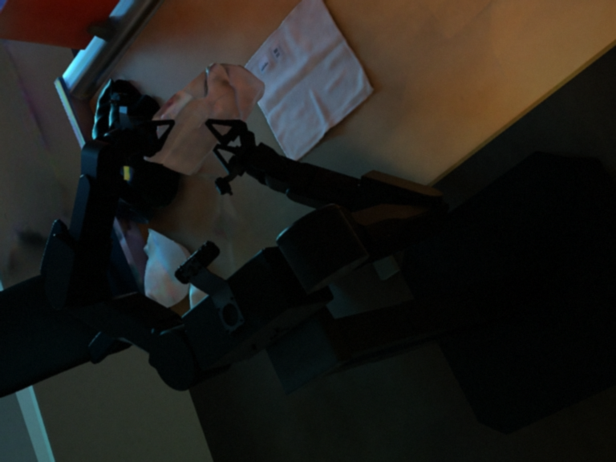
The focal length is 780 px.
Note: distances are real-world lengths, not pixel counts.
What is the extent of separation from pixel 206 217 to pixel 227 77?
1.598 feet

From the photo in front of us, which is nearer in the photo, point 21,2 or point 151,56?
point 21,2

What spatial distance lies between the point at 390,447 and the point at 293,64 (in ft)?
4.73

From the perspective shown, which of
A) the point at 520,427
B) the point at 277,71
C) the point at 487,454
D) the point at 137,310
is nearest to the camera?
the point at 137,310

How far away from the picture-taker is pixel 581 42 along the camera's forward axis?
56.47 inches

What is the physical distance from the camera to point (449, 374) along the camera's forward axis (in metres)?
2.52

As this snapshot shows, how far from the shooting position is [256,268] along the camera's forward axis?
4.325 ft

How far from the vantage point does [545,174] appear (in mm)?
2015

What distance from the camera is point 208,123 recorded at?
5.477 ft

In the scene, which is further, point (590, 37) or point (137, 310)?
point (137, 310)

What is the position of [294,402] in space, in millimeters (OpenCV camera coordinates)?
(-50, 652, 2980)

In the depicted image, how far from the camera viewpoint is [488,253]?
213.6cm

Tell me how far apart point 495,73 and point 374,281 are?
125.6 cm

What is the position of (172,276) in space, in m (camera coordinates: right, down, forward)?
(-0.372, 0.125, 2.152)

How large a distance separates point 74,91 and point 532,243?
1.45 meters

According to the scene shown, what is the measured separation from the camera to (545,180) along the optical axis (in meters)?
2.02

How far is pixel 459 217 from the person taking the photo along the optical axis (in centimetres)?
218.8

